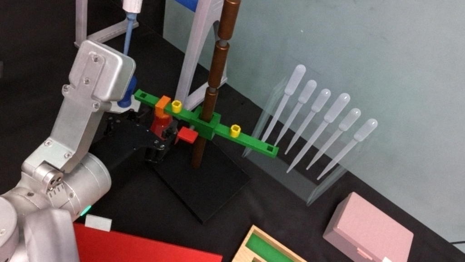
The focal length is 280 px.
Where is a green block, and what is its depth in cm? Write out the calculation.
Position in the image: (205, 129)
Edges: (163, 111), (274, 157)
Apparent span = √((274 - 163)² + (157 - 111)²) = 120 px
Actual span ≈ 17.5 cm
Distance = focal length · actual span / apparent span = 280 · 17.5 / 120 = 40.8 cm
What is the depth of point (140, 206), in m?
0.455
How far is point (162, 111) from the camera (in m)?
0.409
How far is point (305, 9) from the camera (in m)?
0.757
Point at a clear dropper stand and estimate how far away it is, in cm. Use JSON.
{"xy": [295, 185], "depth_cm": 52.9}
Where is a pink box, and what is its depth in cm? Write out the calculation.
Position in the image: (349, 233)
Edges: (353, 260), (385, 214)
Apparent span = √((385 - 353)² + (260 - 214)²) = 56 px
Actual span ≈ 9.5 cm
Distance = focal length · actual span / apparent span = 280 · 9.5 / 56 = 47.5 cm
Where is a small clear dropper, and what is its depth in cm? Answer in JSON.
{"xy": [306, 93], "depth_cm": 39.5}
